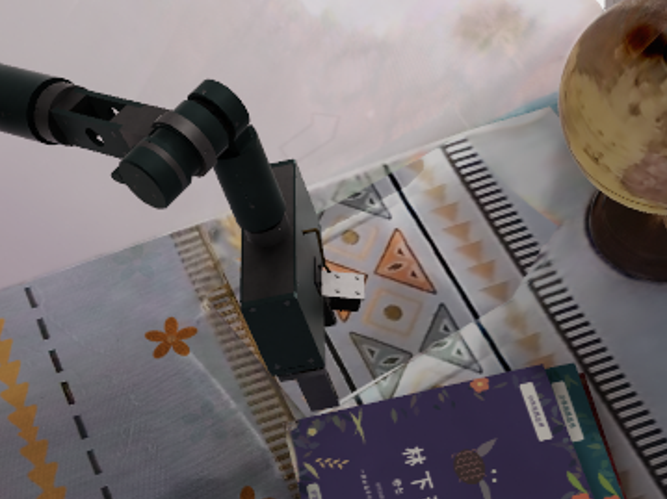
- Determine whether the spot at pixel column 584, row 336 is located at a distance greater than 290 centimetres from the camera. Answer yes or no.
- no
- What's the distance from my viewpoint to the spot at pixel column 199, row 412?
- Around 157 centimetres.
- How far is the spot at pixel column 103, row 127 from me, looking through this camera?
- It's 129 centimetres away.
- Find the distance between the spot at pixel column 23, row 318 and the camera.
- Roughly 165 centimetres.
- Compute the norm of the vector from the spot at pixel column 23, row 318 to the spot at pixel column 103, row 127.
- Around 41 centimetres.
